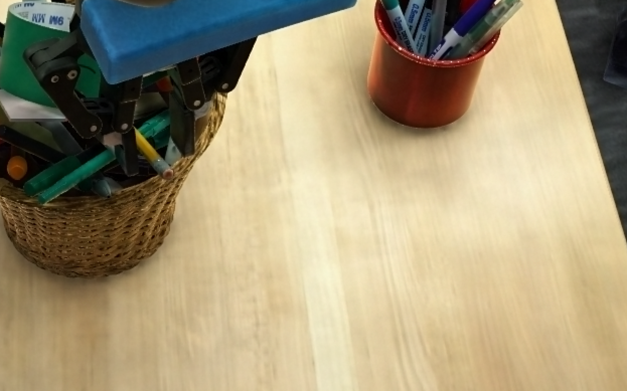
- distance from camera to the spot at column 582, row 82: 248.5 centimetres
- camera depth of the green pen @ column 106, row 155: 87.5 centimetres
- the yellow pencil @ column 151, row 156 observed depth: 86.4 centimetres
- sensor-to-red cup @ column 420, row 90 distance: 104.5 centimetres
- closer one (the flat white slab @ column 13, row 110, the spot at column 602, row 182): The flat white slab @ column 13, row 110
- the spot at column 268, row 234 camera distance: 101.3 centimetres
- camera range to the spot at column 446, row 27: 106.0 centimetres
